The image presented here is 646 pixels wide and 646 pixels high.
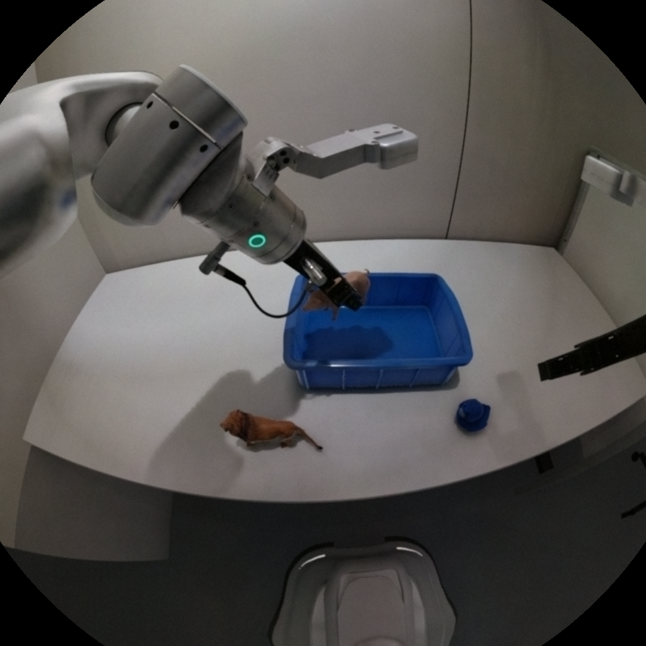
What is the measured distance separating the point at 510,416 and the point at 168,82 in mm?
490

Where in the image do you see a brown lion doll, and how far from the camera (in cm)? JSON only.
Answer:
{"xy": [238, 422], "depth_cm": 26.7}

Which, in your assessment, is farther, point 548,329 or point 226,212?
point 548,329

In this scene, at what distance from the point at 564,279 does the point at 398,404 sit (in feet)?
2.058

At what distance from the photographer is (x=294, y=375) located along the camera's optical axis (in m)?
0.386

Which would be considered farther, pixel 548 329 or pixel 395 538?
pixel 395 538

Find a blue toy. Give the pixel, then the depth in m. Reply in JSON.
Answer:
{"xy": [474, 420], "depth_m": 0.289}

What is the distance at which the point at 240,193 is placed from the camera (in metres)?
0.141

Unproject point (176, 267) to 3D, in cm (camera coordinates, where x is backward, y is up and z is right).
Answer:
(-60.6, 14.2, -37.2)

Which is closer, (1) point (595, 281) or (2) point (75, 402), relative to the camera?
(2) point (75, 402)

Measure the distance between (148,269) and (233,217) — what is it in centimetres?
63.6

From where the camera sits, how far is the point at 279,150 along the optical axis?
0.142 meters

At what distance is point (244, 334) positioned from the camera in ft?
1.456

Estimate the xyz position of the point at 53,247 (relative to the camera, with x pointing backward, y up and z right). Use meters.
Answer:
(-0.406, 0.187, -0.669)

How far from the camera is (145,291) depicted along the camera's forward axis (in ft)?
1.801

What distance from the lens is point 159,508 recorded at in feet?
2.361

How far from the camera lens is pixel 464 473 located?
26.8 centimetres

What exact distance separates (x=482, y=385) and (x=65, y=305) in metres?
0.922

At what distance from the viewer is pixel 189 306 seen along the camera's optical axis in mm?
501
